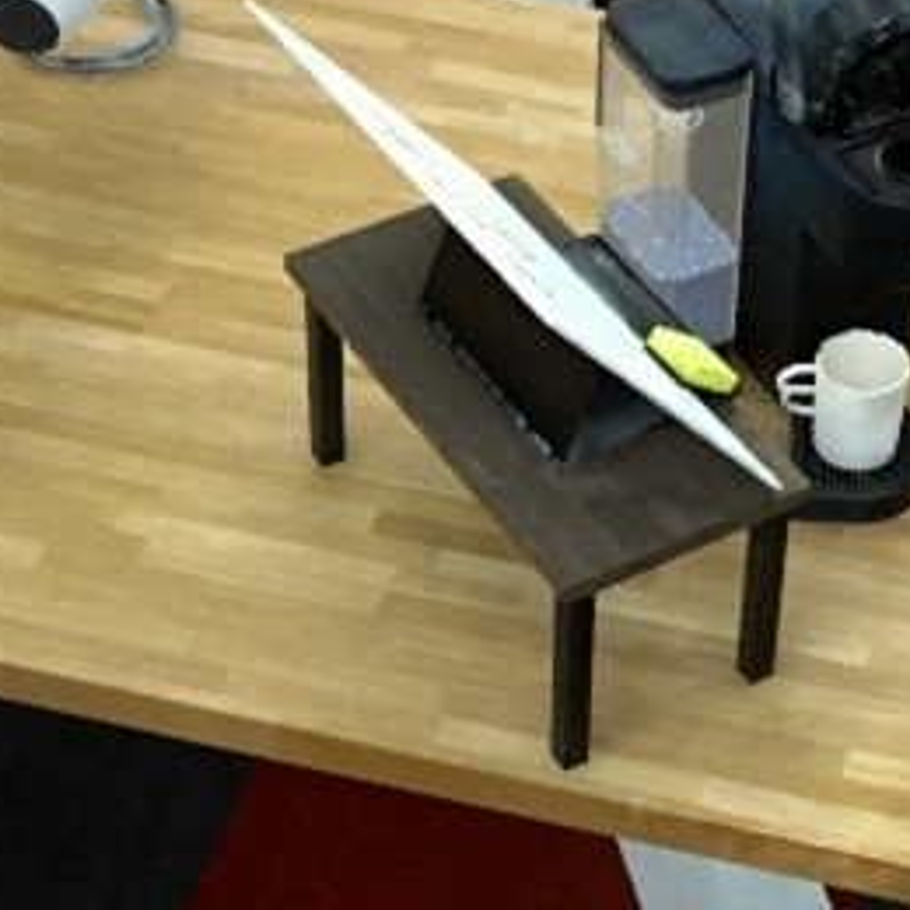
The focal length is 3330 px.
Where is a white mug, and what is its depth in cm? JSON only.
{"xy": [859, 411], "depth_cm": 250.8}
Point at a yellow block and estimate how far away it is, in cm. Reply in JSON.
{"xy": [708, 376], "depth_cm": 231.7}
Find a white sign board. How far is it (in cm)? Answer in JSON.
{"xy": [554, 379], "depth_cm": 228.9}
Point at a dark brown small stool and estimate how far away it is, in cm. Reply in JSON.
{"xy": [355, 278], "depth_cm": 243.0}
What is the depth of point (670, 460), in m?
2.305
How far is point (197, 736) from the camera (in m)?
2.395
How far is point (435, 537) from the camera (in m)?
2.515
